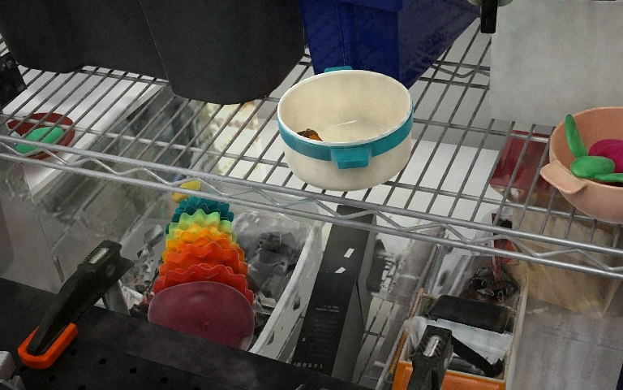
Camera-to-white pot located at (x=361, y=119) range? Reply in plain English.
The estimated depth of the white pot located at (x=361, y=119) from the camera is 0.943 m.

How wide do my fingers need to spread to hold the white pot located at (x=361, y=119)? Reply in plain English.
Width-wise, the white pot located at (x=361, y=119) comes in at 0.119 m.

